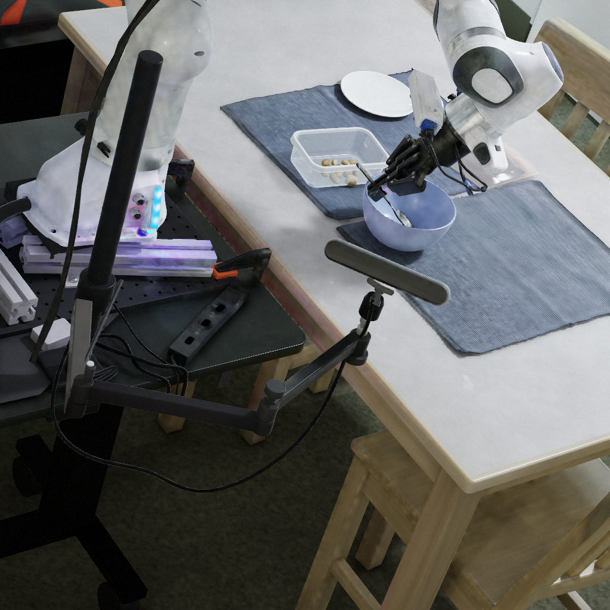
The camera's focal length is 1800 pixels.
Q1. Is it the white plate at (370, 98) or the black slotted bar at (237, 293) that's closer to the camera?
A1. the black slotted bar

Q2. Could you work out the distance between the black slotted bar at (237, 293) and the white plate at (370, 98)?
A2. around 0.65 m

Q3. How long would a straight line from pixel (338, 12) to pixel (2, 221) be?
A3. around 1.10 m

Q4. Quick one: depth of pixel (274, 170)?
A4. around 2.93 m

